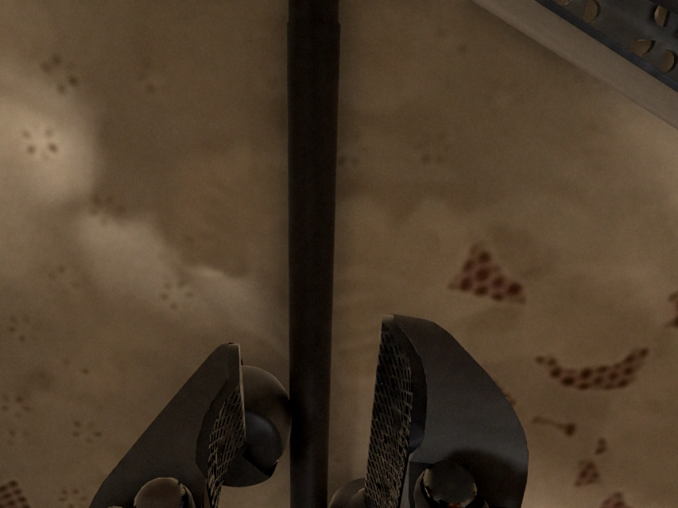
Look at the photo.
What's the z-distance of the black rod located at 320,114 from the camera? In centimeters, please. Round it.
13 cm
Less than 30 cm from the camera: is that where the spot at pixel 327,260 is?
Yes
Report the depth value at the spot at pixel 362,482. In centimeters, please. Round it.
18 cm
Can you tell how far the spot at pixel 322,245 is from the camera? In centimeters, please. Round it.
14 cm
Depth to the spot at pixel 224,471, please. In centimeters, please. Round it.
11 cm
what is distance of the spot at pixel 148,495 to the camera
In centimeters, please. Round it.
8 cm
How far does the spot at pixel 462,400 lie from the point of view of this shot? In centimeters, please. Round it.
8 cm
